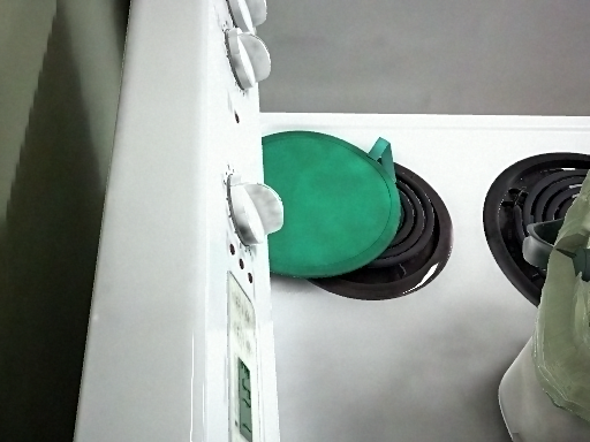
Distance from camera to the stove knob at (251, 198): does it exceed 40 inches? No
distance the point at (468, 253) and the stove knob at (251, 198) 13 inches
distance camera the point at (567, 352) 15 inches
